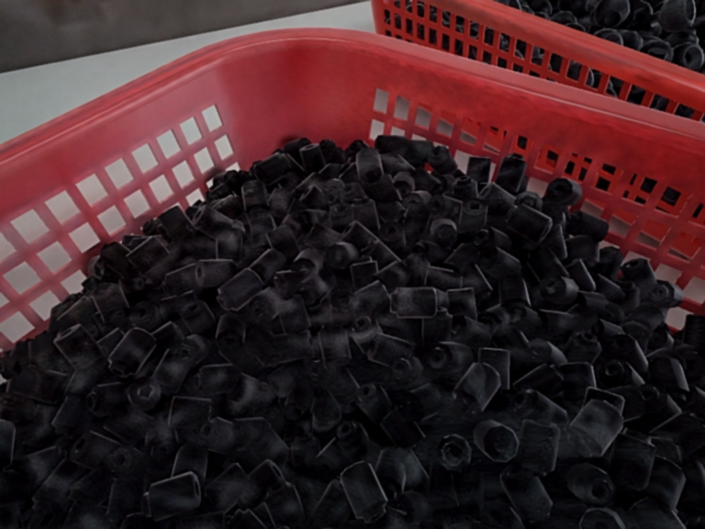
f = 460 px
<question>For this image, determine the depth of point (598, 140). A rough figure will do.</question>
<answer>About 15 cm.</answer>
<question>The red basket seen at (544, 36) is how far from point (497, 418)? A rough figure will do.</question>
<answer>The distance is about 18 cm.</answer>
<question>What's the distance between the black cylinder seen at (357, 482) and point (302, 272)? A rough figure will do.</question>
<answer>It's about 6 cm.</answer>
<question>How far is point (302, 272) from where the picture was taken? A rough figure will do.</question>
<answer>15 cm.</answer>
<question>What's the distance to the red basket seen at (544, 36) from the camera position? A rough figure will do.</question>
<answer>Its depth is about 21 cm.</answer>
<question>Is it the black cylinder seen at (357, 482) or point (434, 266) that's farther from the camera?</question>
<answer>My answer is point (434, 266).</answer>
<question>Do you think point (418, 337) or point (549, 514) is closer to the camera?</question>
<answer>Should be point (549, 514).</answer>
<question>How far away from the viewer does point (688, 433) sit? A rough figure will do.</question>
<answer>About 12 cm from the camera.</answer>
